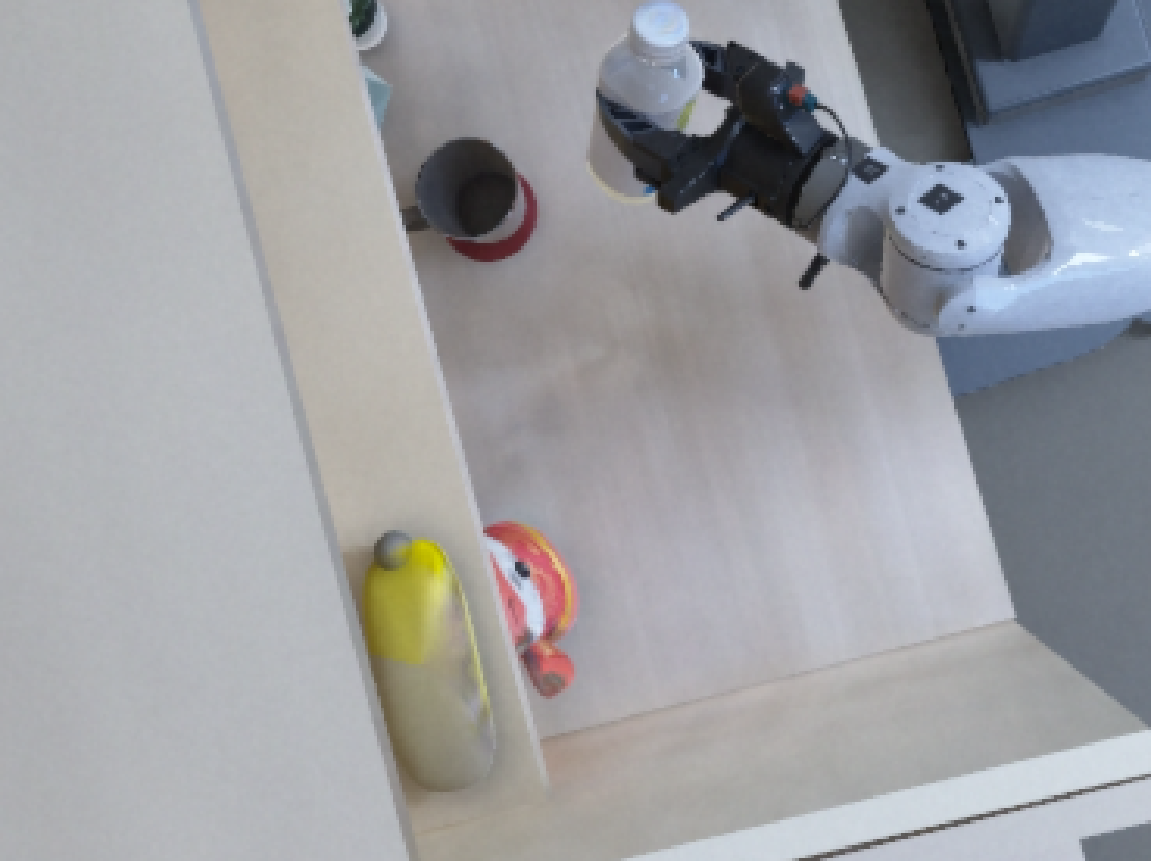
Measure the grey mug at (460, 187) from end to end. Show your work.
Real span ≈ 9.6 cm
Endpoints: (415, 182), (523, 195)
Span in pixels = sqrt((523 - 415)^2 + (195 - 182)^2) = 109 px
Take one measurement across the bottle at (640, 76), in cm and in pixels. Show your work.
Real span ≈ 7.1 cm
Endpoints: (599, 64), (698, 93)
Span in pixels = sqrt((698 - 599)^2 + (93 - 64)^2) = 103 px
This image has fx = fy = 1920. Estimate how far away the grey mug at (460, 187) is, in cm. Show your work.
Depth = focal length * real span / span in pixels = 1920 * 9.6 / 109 = 169.1 cm
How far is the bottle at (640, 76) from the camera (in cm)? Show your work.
Depth = focal length * real span / span in pixels = 1920 * 7.1 / 103 = 132.3 cm
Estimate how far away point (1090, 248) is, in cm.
121.6
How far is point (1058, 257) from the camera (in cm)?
121.5
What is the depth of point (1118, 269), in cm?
122.1
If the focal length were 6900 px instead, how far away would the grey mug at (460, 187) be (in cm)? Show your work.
Depth = focal length * real span / span in pixels = 6900 * 9.6 / 109 = 607.7 cm
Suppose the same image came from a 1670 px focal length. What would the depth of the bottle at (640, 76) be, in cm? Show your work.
Depth = focal length * real span / span in pixels = 1670 * 7.1 / 103 = 115.1 cm
